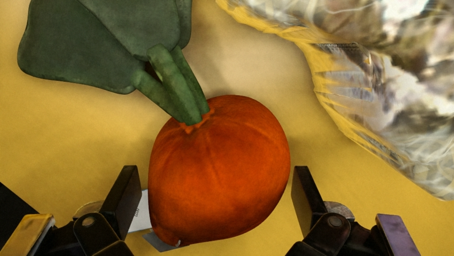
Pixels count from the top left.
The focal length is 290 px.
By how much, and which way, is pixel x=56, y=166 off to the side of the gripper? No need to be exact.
4 inches to the left
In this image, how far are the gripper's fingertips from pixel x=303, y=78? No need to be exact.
3 inches
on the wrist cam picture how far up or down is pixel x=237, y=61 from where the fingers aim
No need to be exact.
2 inches up
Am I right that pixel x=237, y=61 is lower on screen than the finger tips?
no
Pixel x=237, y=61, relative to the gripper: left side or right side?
right
